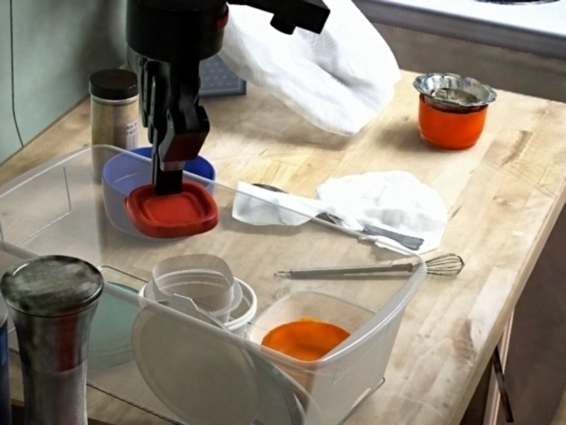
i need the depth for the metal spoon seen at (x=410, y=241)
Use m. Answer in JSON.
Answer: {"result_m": 1.38}
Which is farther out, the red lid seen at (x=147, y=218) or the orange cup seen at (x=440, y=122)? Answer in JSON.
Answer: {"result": "orange cup"}
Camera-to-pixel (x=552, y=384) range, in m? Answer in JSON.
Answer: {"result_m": 2.11}
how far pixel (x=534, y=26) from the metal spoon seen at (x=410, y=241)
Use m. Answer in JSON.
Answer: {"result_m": 0.61}
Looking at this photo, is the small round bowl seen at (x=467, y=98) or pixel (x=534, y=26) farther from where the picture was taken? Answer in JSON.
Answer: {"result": "pixel (x=534, y=26)"}
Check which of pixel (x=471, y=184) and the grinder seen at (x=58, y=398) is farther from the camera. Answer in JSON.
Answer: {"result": "pixel (x=471, y=184)"}
